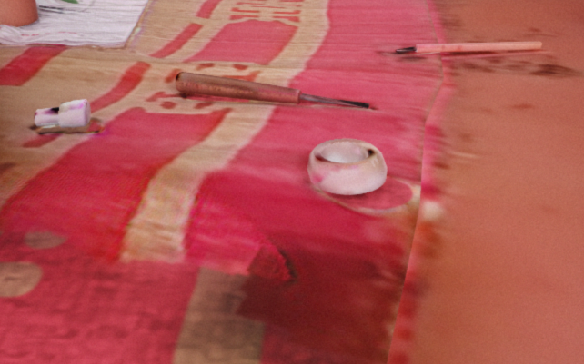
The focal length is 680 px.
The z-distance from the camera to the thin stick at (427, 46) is 68.5 cm.
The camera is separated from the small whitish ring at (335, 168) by 41.8 cm.
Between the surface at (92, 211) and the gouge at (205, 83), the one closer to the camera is the surface at (92, 211).
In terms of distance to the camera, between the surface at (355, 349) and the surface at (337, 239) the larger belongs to the surface at (337, 239).
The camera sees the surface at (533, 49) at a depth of 71.4 cm.
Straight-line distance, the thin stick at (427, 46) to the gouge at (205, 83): 24.3 cm.
